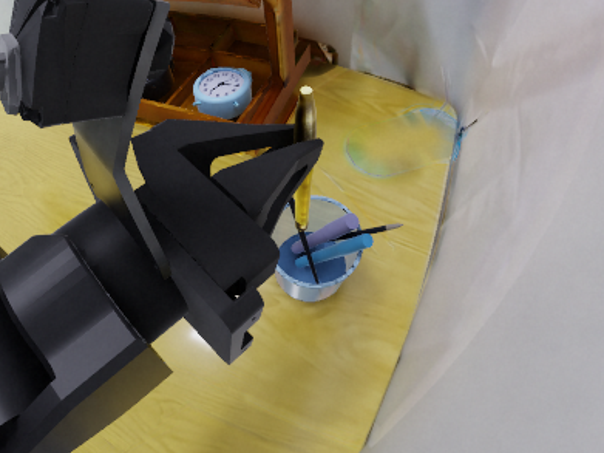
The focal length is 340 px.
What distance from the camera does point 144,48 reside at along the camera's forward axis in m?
0.053

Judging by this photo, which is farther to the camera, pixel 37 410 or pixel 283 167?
pixel 283 167

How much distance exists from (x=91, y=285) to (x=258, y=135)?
9.3cm

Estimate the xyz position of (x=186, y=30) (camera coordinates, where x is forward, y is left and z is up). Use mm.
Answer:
(578, 223, 394)

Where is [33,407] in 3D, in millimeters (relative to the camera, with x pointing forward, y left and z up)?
(65, 74, -51)

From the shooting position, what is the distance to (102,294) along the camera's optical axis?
8.4 centimetres

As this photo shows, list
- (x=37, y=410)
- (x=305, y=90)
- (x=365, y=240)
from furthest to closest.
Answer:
(x=365, y=240), (x=305, y=90), (x=37, y=410)

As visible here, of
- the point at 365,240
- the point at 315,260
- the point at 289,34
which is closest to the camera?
the point at 365,240

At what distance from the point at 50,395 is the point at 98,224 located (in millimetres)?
56

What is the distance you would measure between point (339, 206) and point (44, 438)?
0.310 m

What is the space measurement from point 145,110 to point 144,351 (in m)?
0.482

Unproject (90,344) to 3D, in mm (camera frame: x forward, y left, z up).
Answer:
(77, 58, -32)

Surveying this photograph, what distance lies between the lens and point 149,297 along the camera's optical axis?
0.326ft

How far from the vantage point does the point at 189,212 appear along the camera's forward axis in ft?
0.337

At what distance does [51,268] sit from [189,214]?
0.046 meters

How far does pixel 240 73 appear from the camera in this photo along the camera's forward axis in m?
0.467

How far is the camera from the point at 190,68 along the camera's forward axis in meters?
0.538

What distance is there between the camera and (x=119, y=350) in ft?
0.258

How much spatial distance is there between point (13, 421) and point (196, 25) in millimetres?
676

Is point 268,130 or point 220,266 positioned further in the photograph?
point 268,130

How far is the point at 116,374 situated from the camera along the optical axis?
3.09 inches

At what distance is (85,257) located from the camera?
0.296ft

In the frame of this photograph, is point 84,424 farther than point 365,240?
No
